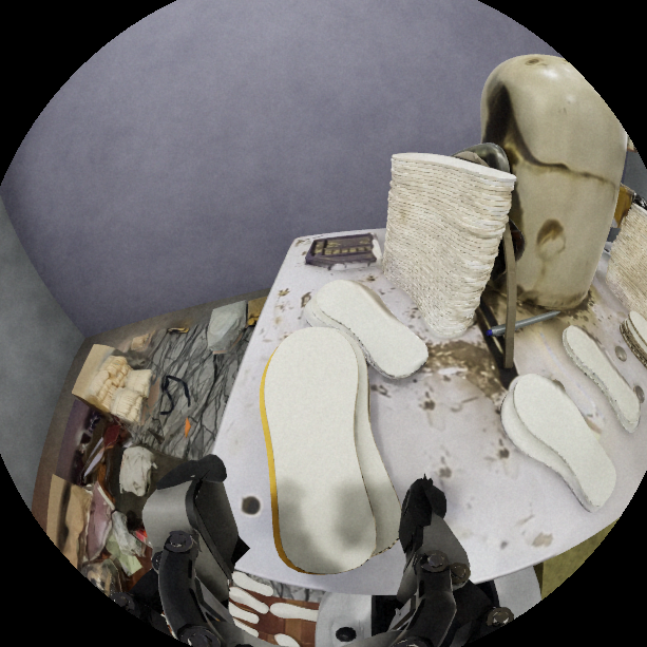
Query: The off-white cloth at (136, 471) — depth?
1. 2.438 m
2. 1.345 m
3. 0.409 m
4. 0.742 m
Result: 4.
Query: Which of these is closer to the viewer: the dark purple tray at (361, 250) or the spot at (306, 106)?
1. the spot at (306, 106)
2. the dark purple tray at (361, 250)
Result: 2.
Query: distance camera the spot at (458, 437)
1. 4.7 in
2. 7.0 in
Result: 2.
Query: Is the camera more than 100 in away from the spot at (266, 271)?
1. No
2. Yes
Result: 1.
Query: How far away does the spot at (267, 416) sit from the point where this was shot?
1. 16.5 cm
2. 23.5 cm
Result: 1.
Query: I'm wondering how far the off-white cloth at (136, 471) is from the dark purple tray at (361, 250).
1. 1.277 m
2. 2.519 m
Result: 1.
